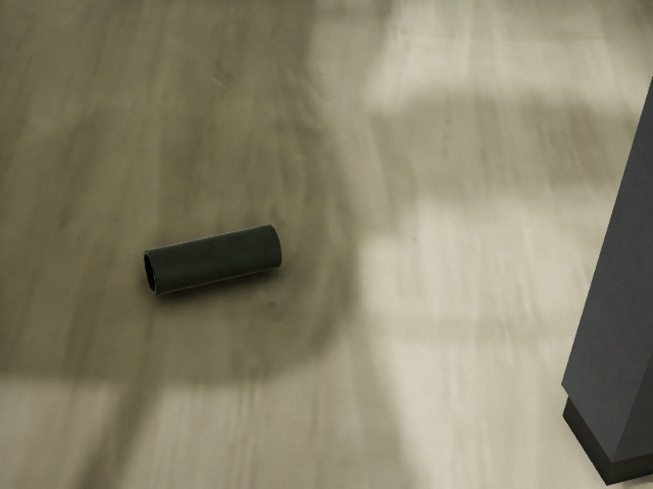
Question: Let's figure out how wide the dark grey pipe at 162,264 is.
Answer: 2.0 cm wide.

